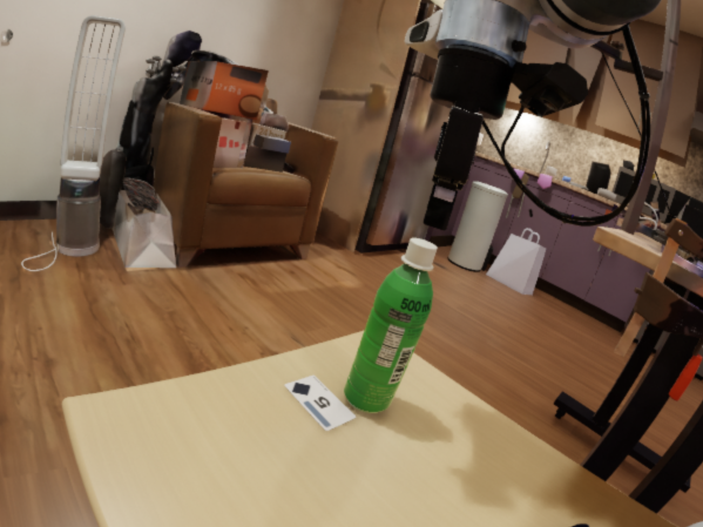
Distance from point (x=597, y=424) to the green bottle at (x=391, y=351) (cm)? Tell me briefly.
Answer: The distance is about 120.2 cm.
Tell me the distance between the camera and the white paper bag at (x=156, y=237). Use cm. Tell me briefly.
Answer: Looks like 146.1 cm.
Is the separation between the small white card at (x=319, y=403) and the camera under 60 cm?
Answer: yes
